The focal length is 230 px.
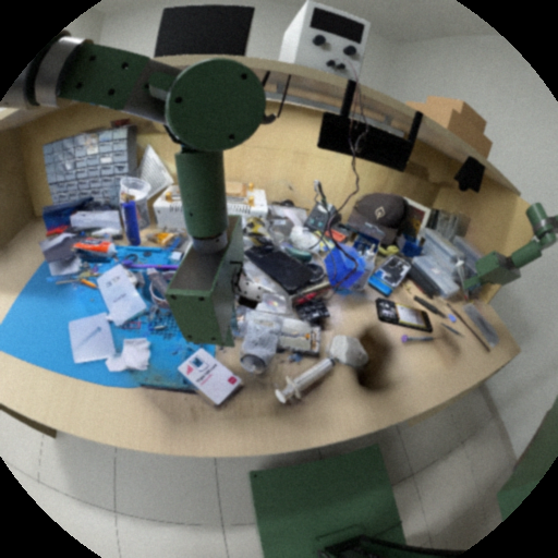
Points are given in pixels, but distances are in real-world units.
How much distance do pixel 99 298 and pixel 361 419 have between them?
54.7 centimetres

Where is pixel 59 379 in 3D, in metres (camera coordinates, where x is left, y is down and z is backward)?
(0.372, 0.171, -0.229)

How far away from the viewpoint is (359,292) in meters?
0.542

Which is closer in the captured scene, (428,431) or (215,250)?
(215,250)

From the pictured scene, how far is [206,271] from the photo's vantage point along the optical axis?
0.195 m

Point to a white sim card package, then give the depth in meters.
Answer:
(206, 379), 0.307 meters

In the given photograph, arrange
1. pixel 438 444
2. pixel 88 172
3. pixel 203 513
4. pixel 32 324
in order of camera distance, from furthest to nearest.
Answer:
pixel 438 444 → pixel 203 513 → pixel 88 172 → pixel 32 324

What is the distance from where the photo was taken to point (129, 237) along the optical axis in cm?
49.9

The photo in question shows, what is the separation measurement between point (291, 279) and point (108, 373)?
15.39 inches

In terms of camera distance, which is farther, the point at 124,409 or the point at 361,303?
the point at 361,303

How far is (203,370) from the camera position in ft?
1.043

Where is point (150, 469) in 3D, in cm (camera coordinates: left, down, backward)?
(55.2, 82.0, -62.5)

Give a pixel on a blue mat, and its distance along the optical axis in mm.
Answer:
(47, 322), 291 mm

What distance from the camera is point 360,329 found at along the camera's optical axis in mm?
449

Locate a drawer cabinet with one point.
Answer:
(117, 143)

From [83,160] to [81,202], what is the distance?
142 mm

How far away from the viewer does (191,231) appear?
0.200 m

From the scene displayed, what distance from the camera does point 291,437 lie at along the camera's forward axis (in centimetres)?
26.9

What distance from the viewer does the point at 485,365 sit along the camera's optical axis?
1.321ft

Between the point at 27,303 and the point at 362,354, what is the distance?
761mm
